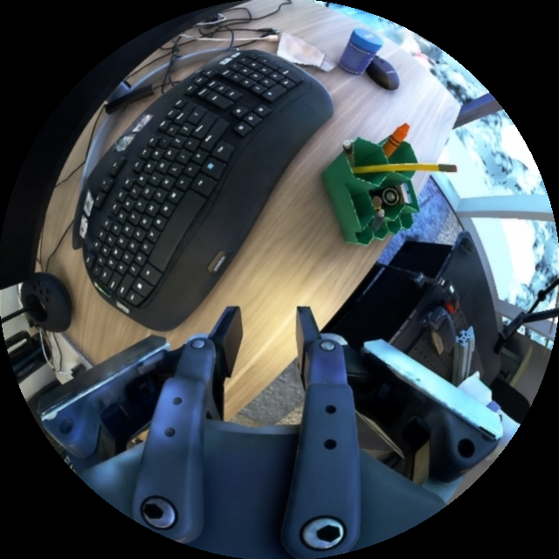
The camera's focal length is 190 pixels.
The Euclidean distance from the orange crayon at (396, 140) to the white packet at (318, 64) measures 0.23m.
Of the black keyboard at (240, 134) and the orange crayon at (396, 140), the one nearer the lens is the orange crayon.
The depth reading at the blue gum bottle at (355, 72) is 0.19m.
